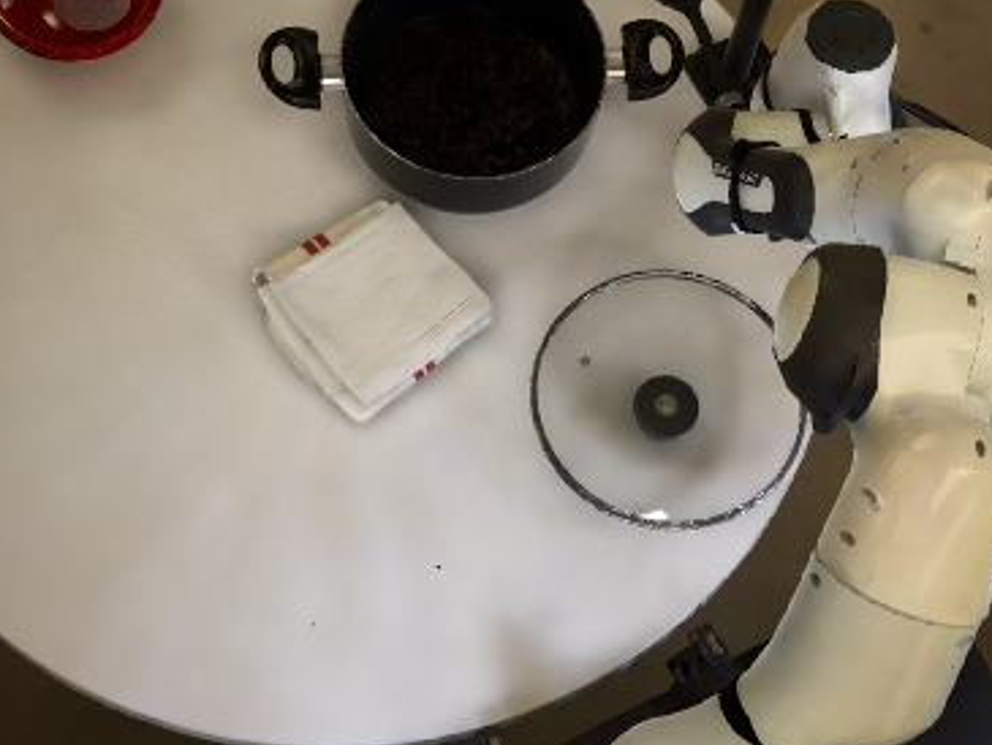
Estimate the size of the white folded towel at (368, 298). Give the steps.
Real span ≈ 17.2 cm
Endpoints: (291, 361), (437, 243)
Span in pixels = √((437 − 291)² + (361 − 243)²) = 188 px
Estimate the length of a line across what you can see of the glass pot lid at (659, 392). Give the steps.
Real span ≈ 24.7 cm
Endpoints: (617, 277), (710, 527)
Span in pixels = √((710 − 617)² + (527 − 277)²) = 267 px
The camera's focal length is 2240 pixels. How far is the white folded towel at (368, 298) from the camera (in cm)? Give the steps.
Distance = focal length × real span / span in pixels = 2240 × 17.2 / 188 = 204.9 cm
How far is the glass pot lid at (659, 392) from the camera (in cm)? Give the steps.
Distance = focal length × real span / span in pixels = 2240 × 24.7 / 267 = 207.2 cm
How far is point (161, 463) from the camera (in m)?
1.953
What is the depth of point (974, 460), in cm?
130.0
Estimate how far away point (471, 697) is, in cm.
190.5
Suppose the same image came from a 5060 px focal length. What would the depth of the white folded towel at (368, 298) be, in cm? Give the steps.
Distance = focal length × real span / span in pixels = 5060 × 17.2 / 188 = 462.9 cm
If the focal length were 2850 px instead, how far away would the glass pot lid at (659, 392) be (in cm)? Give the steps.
Distance = focal length × real span / span in pixels = 2850 × 24.7 / 267 = 263.7 cm
